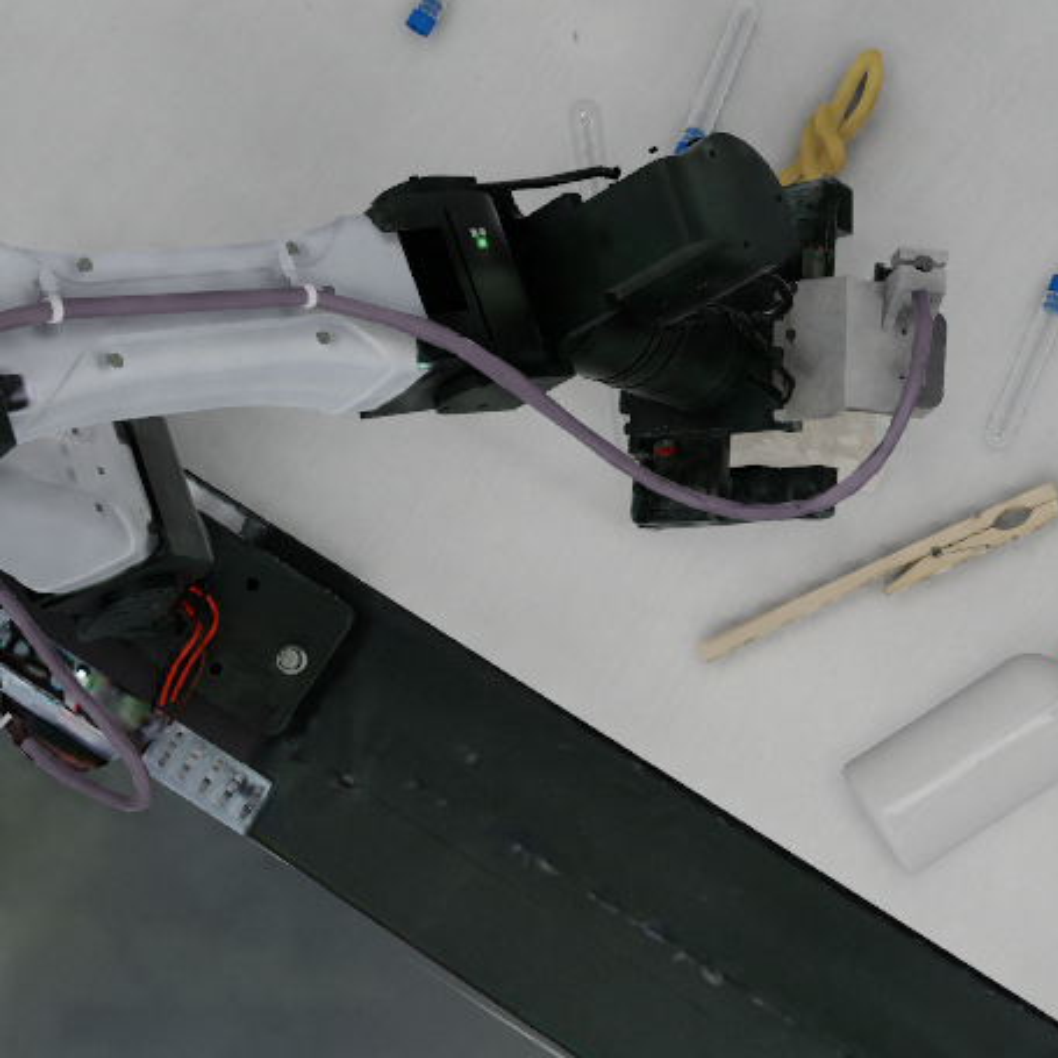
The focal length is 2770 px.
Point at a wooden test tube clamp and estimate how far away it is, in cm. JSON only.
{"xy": [963, 542], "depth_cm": 126.1}
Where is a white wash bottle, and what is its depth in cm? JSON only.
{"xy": [1001, 766], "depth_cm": 120.1}
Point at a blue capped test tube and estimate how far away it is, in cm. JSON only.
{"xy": [1035, 342], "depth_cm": 127.5}
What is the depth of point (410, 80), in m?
1.33
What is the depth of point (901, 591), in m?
1.27
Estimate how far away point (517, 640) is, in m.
1.28
